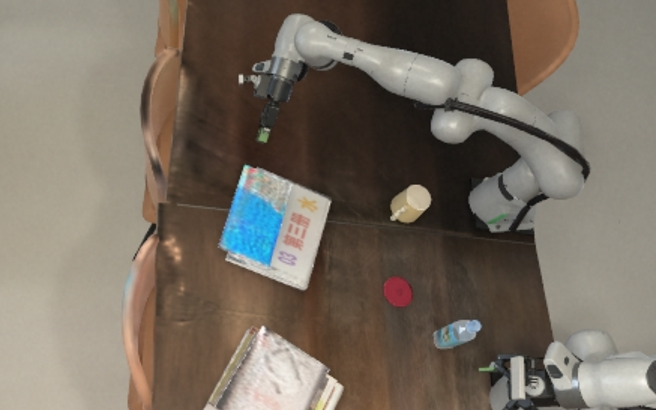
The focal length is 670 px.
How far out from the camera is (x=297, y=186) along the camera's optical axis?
1.952 metres

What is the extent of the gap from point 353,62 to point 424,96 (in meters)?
0.196

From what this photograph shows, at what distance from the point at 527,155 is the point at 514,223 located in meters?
0.304

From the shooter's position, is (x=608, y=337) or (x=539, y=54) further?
(x=539, y=54)

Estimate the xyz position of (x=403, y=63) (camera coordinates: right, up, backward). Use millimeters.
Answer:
(180, 349, -1736)

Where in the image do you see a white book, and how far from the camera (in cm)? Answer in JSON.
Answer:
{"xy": [290, 266], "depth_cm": 184.0}

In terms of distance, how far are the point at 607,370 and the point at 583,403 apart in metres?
0.081

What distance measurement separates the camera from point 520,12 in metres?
2.884

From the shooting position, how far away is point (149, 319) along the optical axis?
1.970m

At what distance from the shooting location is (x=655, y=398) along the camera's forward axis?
1265 millimetres

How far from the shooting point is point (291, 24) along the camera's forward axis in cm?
184.1

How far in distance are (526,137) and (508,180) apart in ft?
0.887

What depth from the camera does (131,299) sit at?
1633 mm

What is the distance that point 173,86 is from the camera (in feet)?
7.128

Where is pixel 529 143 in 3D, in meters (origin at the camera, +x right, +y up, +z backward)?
(0.502, 0.153, -1.807)

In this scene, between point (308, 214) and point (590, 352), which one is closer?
point (590, 352)

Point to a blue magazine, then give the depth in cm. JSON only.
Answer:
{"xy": [252, 221], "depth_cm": 184.8}

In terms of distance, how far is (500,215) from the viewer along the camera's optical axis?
211.7 cm

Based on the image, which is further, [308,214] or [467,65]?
[308,214]
